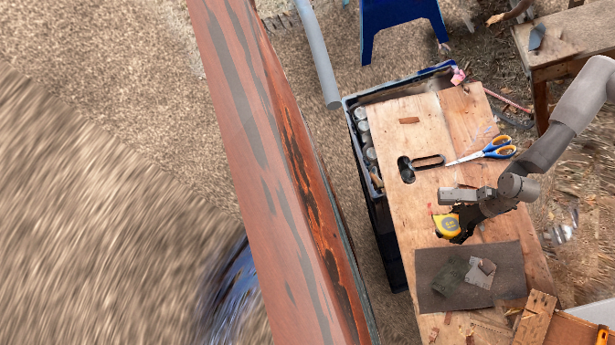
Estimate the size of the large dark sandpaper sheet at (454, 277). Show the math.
Actual span ≈ 27.9 cm
Opposite edges: (415, 282), (522, 270)
Span in the image = sqrt((522 - 415)^2 + (282 - 270)^2) = 108 px
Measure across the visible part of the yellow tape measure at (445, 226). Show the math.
Actual span ≈ 7.1 cm
Opposite edges: (444, 213), (447, 240)
Span in the image = sqrt((447 - 444)^2 + (240 - 213)^2) = 27 px
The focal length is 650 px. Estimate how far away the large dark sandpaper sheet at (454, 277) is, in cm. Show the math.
Depth = focal length * actual span / span in the image = 650 * 27.9 / 108 = 167.9 cm
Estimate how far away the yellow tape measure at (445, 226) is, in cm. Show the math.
Depth = focal length * actual span / span in the image = 650 * 7.1 / 27 = 170.9 cm
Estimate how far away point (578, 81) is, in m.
1.505
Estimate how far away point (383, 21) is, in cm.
297.4
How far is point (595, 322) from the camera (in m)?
2.200
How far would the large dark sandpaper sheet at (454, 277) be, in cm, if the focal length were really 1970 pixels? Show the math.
Depth = focal length * actual span / span in the image = 1970 * 27.9 / 108 = 508.9 cm
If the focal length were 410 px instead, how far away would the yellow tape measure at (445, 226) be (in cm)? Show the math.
Depth = focal length * actual span / span in the image = 410 * 7.1 / 27 = 107.8 cm
